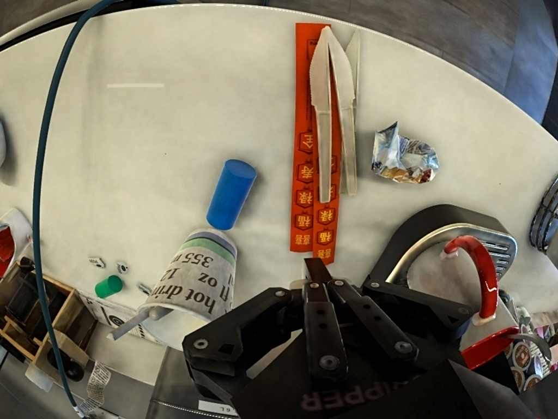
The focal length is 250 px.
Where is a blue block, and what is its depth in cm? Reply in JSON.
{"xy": [220, 214], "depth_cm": 21.6}
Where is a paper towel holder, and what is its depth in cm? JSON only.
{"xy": [555, 215], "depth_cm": 18.7}
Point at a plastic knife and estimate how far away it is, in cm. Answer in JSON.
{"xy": [319, 99], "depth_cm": 17.4}
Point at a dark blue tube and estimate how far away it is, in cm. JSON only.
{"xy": [37, 211], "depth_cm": 15.8}
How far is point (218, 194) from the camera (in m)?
0.209
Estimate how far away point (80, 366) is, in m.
0.319
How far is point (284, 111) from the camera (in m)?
0.193
